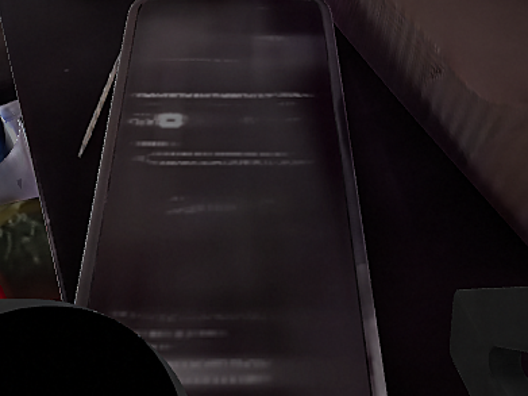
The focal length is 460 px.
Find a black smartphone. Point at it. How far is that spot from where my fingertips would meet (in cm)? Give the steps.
Where the fingertips would meet: at (227, 322), depth ≈ 9.6 cm
Black smartphone: at (219, 87), depth ≈ 16.3 cm
Ahead = object depth - fingertip depth = 16.3 - 9.6 = 6.7 cm
Right of the fingertips ≈ -0.5 cm
Down from the fingertips ≈ -6.6 cm
Straight-line distance = √(ahead² + right² + down²) = √(6.7² + (-0.5)² + (-6.6)²) = 9.4 cm
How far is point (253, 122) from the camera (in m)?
0.155
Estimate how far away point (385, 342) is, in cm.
13.3
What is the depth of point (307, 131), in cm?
15.3
